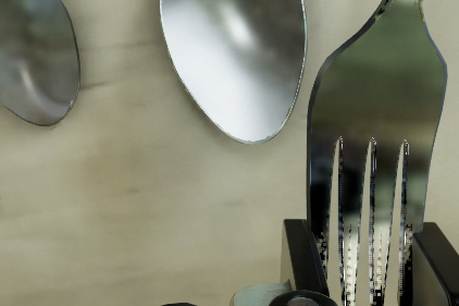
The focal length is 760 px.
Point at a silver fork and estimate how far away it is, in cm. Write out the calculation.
Position in the image: (355, 111)
Edges: (306, 154), (429, 173)
Size in pixels = √((429 − 306)² + (173 − 154)²) = 124 px
Actual size ≈ 2.6 cm
Distance from the camera = focal length × actual size ÷ size in pixels = 760 × 2.6 ÷ 124 = 15.9 cm
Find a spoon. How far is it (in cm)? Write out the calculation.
Position in the image: (260, 24)
Edges: (172, 63), (305, 63)
Size in pixels = 305 − 172 = 133 px
Actual size ≈ 3.9 cm
Distance from the camera = focal length × actual size ÷ size in pixels = 760 × 3.9 ÷ 133 = 22.3 cm
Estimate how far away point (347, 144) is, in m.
0.156
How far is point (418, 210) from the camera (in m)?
0.158
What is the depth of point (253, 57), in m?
0.223
